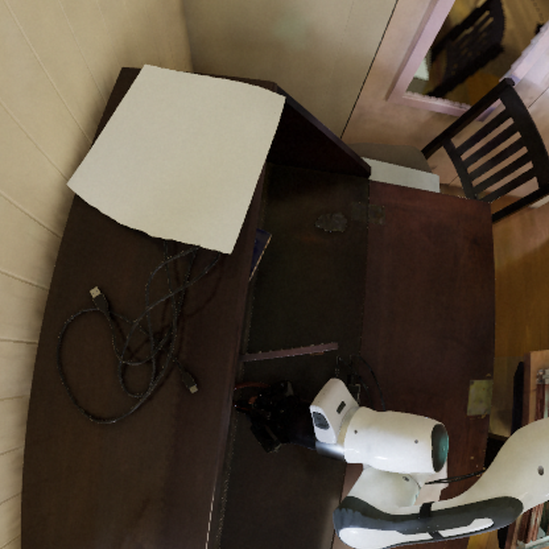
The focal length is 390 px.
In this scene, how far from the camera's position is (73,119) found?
1.619 ft

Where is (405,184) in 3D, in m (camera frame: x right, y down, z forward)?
(0.427, -0.282, 1.188)

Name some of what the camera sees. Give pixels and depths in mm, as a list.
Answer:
- black cable [103, 306]: 473 mm
- white paper sheet [213, 144]: 526 mm

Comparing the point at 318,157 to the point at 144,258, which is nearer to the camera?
the point at 144,258

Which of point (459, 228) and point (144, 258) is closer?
point (144, 258)

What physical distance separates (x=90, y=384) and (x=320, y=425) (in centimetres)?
31.2

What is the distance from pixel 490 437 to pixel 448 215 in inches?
27.40

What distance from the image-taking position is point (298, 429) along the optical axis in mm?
564

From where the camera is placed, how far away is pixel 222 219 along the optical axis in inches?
17.76

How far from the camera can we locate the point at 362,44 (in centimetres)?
94.9

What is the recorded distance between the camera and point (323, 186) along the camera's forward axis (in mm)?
818

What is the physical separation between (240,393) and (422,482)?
366mm

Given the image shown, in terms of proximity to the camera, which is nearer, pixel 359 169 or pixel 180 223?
pixel 180 223

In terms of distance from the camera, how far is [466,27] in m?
0.789

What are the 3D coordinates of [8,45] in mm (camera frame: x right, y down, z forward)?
(-291, -233, 298)

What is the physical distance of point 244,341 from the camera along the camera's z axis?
2.419ft

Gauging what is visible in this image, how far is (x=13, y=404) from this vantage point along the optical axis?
445 mm

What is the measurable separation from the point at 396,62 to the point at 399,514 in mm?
1114
